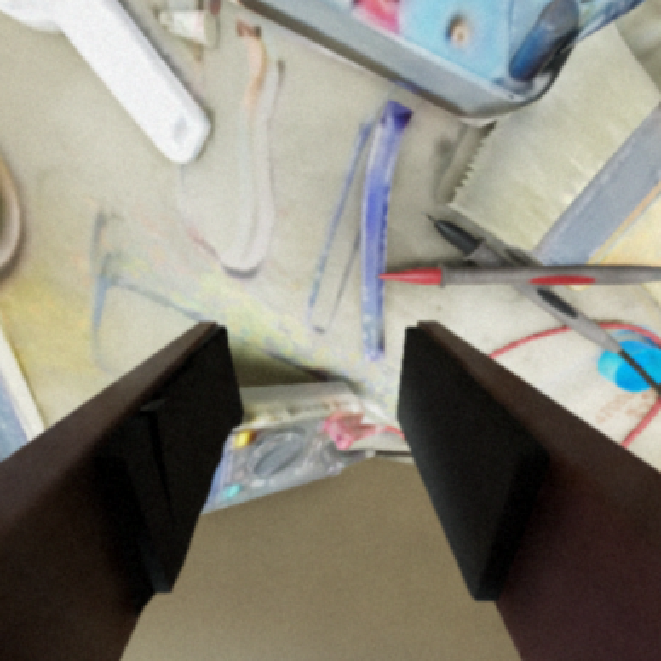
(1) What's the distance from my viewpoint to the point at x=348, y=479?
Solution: About 0.202 m.
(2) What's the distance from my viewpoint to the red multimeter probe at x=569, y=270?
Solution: About 0.142 m.
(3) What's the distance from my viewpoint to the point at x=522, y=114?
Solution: About 0.123 m.
